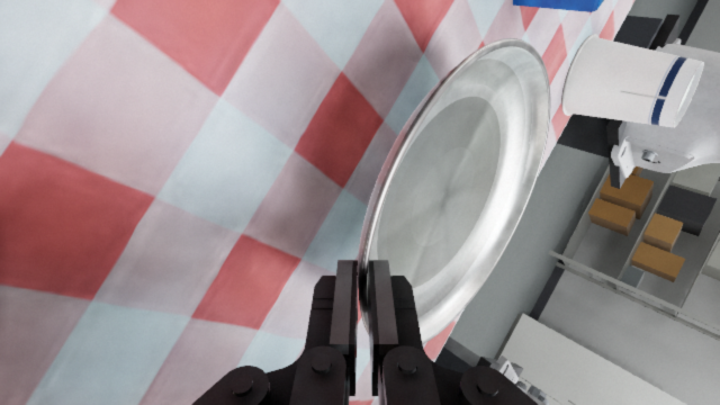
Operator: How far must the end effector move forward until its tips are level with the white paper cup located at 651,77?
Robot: 23.2 centimeters
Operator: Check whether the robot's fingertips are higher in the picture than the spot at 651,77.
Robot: no
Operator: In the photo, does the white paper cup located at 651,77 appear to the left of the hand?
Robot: no
